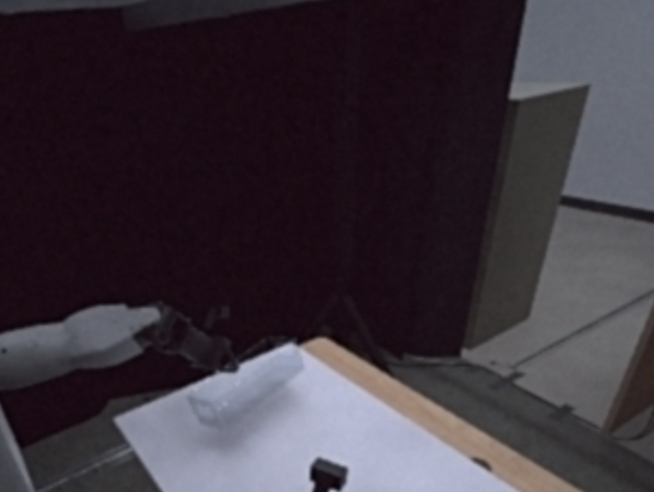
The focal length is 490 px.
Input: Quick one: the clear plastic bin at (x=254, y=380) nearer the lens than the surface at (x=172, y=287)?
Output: Yes.
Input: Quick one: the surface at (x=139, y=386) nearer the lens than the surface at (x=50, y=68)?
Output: No.
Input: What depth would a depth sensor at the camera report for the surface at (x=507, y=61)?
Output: 2.00 m.
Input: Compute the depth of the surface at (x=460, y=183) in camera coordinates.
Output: 2.13 m.
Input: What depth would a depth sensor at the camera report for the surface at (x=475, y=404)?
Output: 2.07 m.
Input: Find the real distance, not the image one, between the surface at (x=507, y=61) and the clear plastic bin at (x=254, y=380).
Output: 1.56 m.
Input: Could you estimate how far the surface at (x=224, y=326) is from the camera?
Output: 2.15 m.
